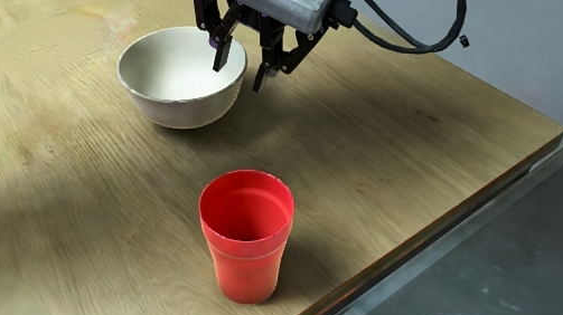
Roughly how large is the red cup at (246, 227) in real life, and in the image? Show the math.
Physical span: about 12.0 cm
Edge pixels: (246, 169), (246, 304)
Span in the image = 304 - 169 = 135 px
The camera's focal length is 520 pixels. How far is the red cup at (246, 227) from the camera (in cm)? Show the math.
Distance from the camera = focal length * physical span / span in the image = 520 * 12.0 / 135 = 46.2 cm
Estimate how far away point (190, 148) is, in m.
0.598
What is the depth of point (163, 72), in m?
0.660
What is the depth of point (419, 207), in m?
0.527
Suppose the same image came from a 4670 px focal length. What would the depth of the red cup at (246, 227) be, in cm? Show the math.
Distance from the camera = focal length * physical span / span in the image = 4670 * 12.0 / 135 = 415.1 cm
